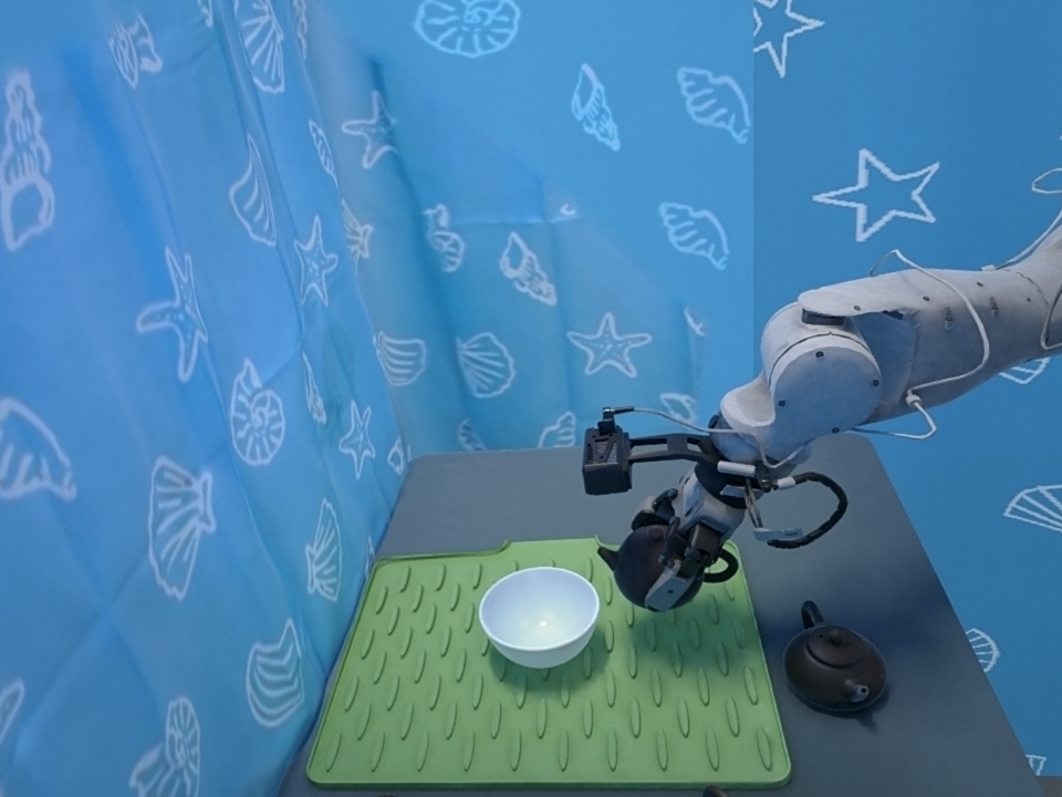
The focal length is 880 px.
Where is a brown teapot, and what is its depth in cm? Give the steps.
Location: (637, 582)
Opposite edges: (602, 545), (650, 586)
Size in pixels = √((650 − 602)² + (586 − 545)²) = 63 px
True size ≈ 5.9 cm
Depth = focal length × true size / size in pixels = 880 × 5.9 / 63 = 82.4 cm
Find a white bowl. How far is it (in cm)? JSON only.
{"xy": [562, 620], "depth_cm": 85.4}
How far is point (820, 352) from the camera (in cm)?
62.3
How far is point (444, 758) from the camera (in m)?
0.748
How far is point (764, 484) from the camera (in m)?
0.664
